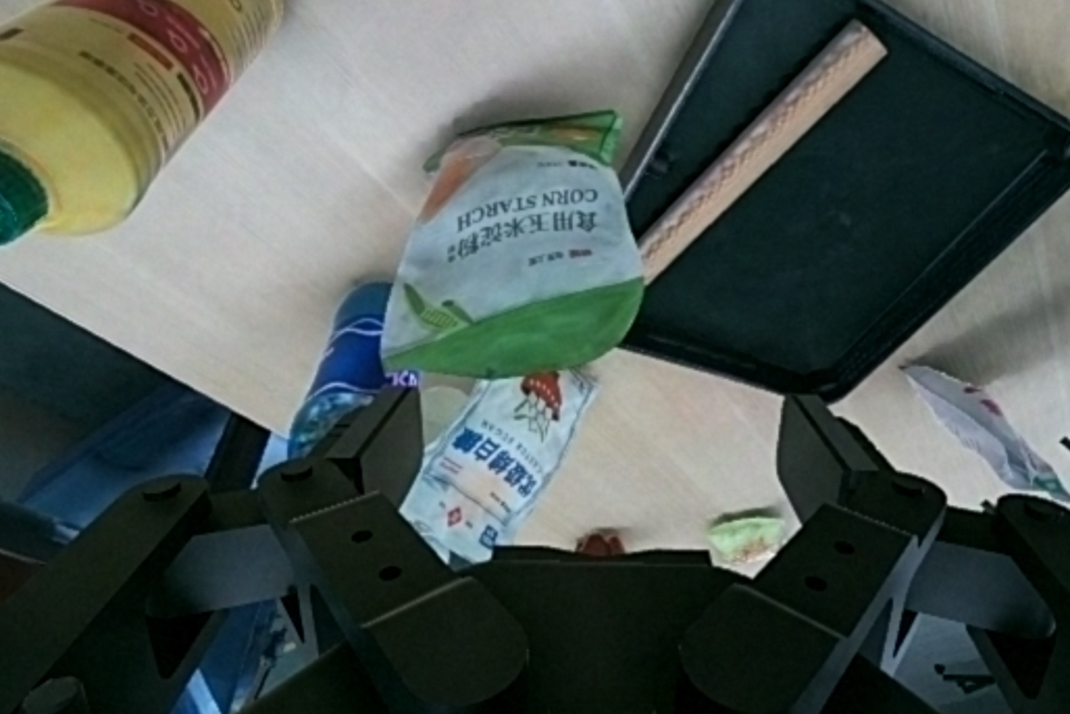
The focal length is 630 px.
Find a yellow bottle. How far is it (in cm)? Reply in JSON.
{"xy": [136, 53], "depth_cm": 21.5}
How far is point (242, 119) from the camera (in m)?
0.38
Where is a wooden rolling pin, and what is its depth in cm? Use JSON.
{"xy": [708, 192], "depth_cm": 41.0}
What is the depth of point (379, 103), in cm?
38.0
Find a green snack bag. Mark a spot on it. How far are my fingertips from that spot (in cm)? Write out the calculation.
Where the fingertips would meet: pixel (600, 416), depth ≈ 15.5 cm
Green snack bag: pixel (731, 536), depth ≈ 74.7 cm
Forward = object depth - fingertip depth = 74.7 - 15.5 = 59.2 cm
Right of the fingertips ≈ 15.9 cm
Down from the fingertips ≈ 21.6 cm
Distance = sqrt(forward^2 + right^2 + down^2) = sqrt(59.2^2 + 15.9^2 + 21.6^2) = 65.0 cm
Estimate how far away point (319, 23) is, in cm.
34.8
